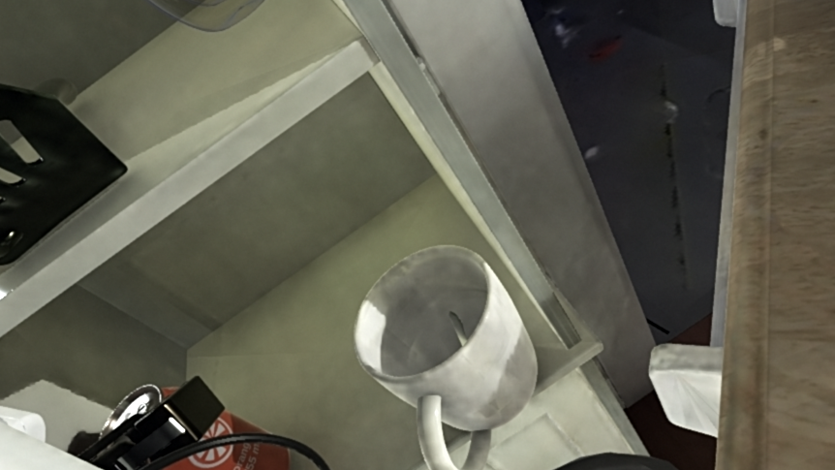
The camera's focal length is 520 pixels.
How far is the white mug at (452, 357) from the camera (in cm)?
32.8
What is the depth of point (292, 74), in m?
0.211
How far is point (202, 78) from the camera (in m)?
0.271
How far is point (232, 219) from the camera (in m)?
0.521
